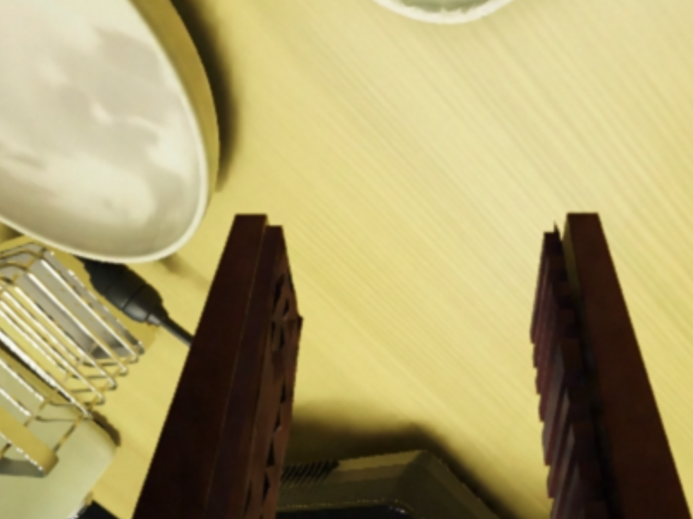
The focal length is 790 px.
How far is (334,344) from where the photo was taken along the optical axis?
43.1 cm

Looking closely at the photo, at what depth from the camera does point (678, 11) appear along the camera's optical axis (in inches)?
8.52

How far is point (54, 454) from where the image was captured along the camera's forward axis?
45.1cm

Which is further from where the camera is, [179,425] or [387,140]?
[387,140]

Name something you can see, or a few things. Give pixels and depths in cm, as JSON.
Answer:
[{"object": "white plate", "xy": [23, 109], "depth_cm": 39.9}, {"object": "black power cord", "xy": [105, 275], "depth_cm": 42.0}]

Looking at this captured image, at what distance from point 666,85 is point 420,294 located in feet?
0.54

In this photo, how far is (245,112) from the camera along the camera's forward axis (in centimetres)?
33.3

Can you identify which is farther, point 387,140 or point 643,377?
point 387,140

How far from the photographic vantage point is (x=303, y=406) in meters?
0.50

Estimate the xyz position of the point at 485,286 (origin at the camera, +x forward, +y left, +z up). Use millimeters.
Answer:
(341, -61, -11)

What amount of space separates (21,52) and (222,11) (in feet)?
0.39

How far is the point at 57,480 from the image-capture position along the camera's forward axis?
63.1 centimetres

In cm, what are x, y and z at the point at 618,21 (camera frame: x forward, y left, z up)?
(22.7, -8.2, 7.2)

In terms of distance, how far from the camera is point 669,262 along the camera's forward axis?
0.28 metres

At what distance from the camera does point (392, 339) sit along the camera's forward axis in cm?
40.3

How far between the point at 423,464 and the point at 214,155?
212mm

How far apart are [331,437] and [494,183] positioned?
0.27 m
